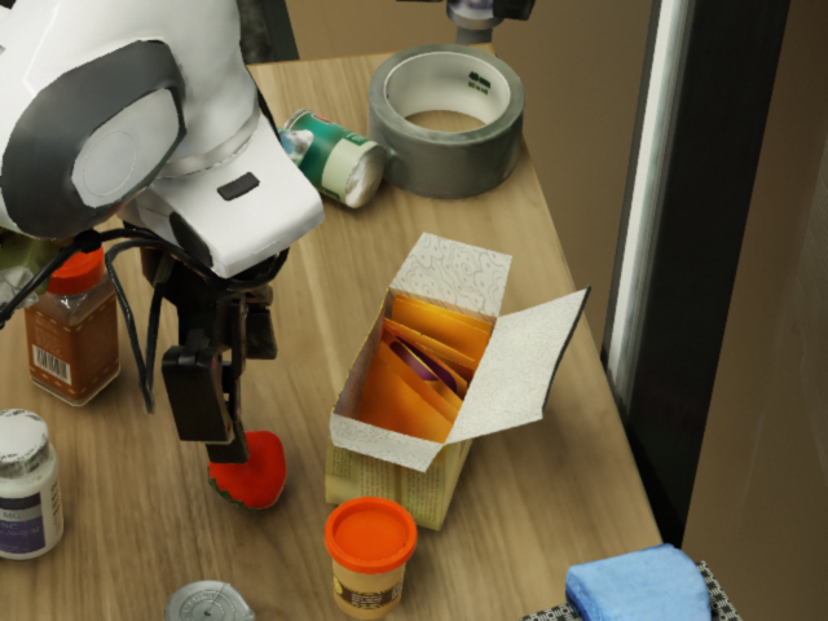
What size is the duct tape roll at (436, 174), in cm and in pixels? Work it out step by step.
True size ≈ 10.3 cm
Edge pixels: (367, 118), (522, 124)
Size in the image = sqrt((522 - 367)^2 + (124 - 118)^2) = 155 px
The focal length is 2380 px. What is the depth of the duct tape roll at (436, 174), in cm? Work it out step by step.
Distance from the camera = focal length * true size / size in the image = 2380 * 10.3 / 155 = 158.2 cm
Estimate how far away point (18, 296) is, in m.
1.104
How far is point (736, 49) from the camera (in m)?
1.312
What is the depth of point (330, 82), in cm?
167.3
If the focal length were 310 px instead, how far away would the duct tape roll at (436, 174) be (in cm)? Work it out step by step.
Distance from the camera = focal length * true size / size in the image = 310 * 10.3 / 155 = 20.6 cm
